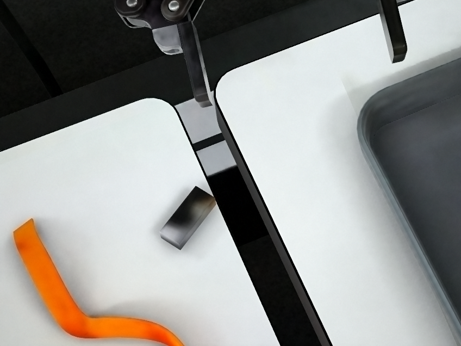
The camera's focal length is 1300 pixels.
What would you say the width of the small rectangular block at (188, 220) is? Answer in millimetres. Use a full sentence.
Answer:
The small rectangular block at (188, 220) is approximately 15 mm in width.
Work out how long the small rectangular block at (188, 220) is. Answer in millimetres. Use a full sentence.
Answer:
From one end to the other, the small rectangular block at (188, 220) is roughly 33 mm.
